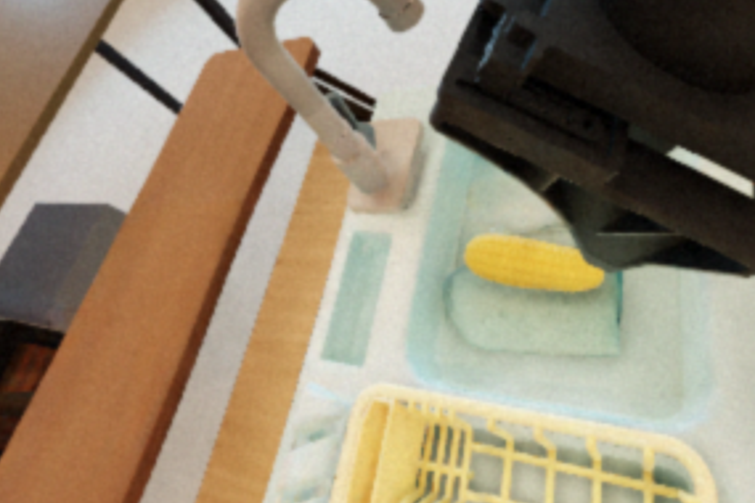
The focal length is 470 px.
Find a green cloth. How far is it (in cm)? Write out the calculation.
Location: (480, 319)
Opposite edges: (448, 308), (622, 314)
Size in pixels = sqrt((622 - 448)**2 + (314 - 308)**2) = 174 px
Real size ~ 11.3 cm
Distance = focal length * real size / size in pixels = 470 * 11.3 / 174 = 30.5 cm
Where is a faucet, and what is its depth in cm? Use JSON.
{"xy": [393, 199], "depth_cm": 33.6}
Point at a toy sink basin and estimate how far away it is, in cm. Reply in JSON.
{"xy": [385, 324], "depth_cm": 30.1}
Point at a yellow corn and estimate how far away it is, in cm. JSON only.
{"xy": [507, 255], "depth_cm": 30.9}
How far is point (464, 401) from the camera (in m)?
0.253
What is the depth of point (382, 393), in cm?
27.3
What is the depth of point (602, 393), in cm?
28.7
